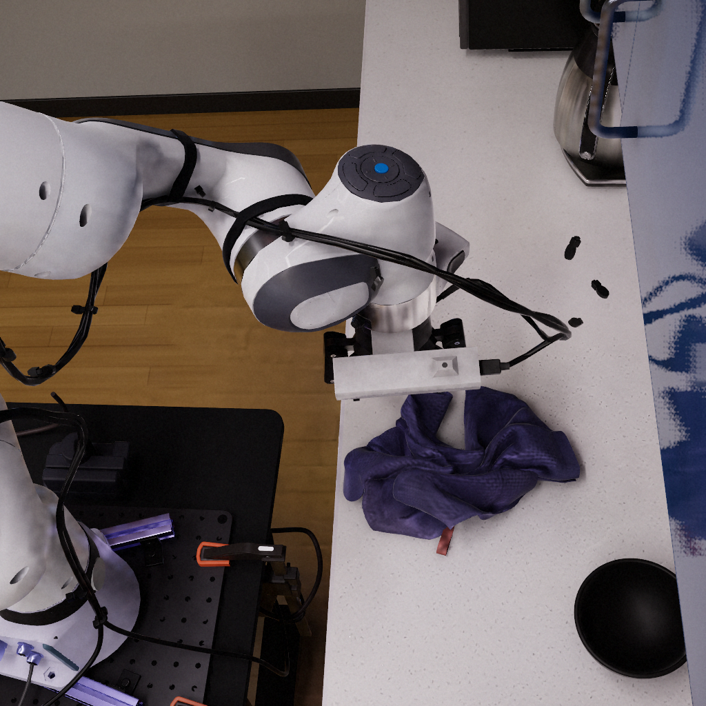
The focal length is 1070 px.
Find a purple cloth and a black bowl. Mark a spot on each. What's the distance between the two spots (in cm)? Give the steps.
Purple cloth: at (498, 450), depth ≈ 118.7 cm
Black bowl: at (646, 616), depth ≈ 110.3 cm
Difference across the image ≈ 21.6 cm
Depth difference = 118.7 - 110.3 = 8.4 cm
Straight-line distance = sqrt(difference across the image^2 + depth difference^2) = sqrt(21.6^2 + 8.4^2) = 23.2 cm
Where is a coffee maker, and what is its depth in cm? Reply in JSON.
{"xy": [588, 173], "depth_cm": 143.8}
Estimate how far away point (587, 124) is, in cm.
132.1
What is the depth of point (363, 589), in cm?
116.0
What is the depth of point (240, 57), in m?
2.669
